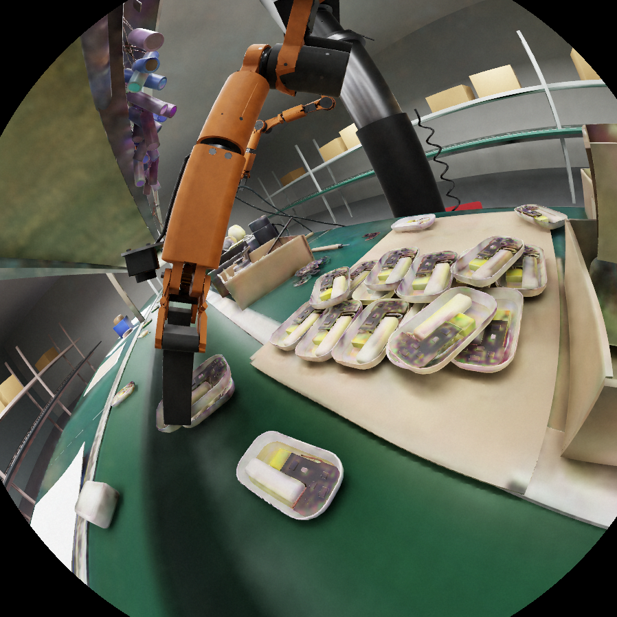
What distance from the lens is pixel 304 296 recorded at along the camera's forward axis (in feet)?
1.325

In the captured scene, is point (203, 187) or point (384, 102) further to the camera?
point (384, 102)

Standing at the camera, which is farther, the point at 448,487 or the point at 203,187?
the point at 203,187

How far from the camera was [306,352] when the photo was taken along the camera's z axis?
0.254 metres

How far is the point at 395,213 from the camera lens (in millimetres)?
633

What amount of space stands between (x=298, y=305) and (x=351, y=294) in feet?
0.361

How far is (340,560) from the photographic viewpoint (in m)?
0.087

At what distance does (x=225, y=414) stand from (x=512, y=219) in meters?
0.462

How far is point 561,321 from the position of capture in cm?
12.0

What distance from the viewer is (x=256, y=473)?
15.4 centimetres

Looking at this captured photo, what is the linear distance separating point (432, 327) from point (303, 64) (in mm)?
250

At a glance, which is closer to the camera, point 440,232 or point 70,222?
point 440,232

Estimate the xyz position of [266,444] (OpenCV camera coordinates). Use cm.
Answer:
(-3.5, 11.2, 18.4)

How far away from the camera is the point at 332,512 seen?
0.116m

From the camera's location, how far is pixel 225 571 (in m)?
0.095

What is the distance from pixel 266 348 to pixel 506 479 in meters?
0.281

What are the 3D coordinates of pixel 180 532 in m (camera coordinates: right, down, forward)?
(-0.112, 0.190, 0.132)
